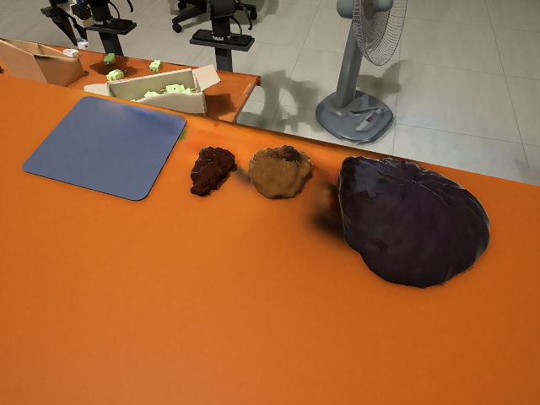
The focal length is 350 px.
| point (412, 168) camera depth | 0.484 m. |
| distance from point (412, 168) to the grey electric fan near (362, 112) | 1.329 m. |
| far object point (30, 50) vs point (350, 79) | Point (350, 79). |
